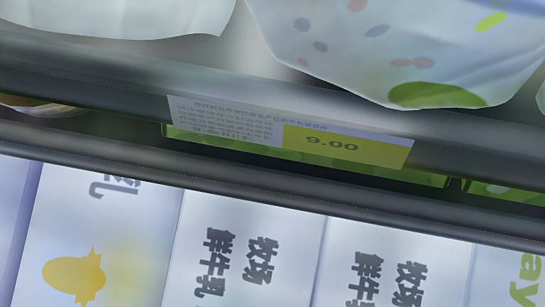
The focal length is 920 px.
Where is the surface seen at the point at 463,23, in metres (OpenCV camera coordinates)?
(0.056, -0.038, 0.269)

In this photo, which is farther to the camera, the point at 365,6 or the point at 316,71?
the point at 316,71

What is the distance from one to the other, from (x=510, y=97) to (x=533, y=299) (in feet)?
1.433

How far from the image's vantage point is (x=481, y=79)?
291 mm

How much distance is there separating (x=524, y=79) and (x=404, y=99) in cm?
3.9

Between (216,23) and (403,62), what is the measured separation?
0.079 metres

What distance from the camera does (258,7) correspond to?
293mm

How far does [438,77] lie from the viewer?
292 millimetres

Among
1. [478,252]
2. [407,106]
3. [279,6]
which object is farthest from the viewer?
[478,252]

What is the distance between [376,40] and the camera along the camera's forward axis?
0.284 m

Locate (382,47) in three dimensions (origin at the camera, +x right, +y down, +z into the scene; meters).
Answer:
(0.034, -0.033, 0.288)

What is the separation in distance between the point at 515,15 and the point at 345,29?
50 millimetres

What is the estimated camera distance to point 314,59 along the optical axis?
29.9cm

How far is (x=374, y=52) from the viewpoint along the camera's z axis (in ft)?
0.951

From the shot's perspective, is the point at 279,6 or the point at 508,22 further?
the point at 279,6

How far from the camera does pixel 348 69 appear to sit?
0.298 metres

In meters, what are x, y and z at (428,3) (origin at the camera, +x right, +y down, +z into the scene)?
(0.046, -0.044, 0.269)

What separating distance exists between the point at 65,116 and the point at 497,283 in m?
0.358

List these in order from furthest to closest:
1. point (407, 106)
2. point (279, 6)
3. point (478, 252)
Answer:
point (478, 252), point (407, 106), point (279, 6)

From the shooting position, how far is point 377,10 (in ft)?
0.900

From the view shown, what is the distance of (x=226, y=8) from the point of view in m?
0.330

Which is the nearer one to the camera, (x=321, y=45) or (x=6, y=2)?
(x=321, y=45)
